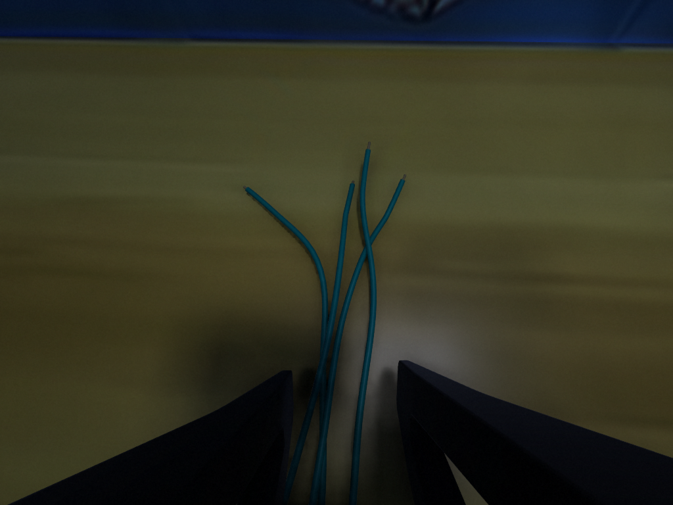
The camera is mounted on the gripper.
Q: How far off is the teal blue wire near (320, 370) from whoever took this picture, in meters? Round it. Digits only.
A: 0.09
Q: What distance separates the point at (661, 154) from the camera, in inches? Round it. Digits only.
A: 5
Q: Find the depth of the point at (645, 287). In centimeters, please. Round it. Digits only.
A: 10
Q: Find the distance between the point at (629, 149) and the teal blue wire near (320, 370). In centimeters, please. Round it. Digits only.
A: 16
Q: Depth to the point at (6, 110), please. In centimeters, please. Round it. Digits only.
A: 15
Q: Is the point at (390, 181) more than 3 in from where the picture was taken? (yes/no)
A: Yes
